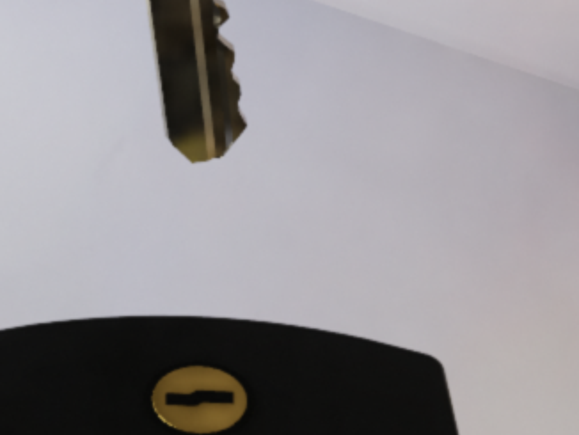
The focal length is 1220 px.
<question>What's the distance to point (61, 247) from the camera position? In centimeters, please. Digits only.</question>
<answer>74.2</answer>
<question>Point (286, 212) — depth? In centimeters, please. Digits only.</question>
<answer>78.8</answer>
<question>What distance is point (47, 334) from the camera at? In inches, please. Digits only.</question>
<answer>5.5</answer>
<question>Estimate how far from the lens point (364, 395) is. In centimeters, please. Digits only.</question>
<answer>13.7</answer>
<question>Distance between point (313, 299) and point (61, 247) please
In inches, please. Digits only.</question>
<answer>6.3</answer>
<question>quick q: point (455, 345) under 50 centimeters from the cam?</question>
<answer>Nope.</answer>
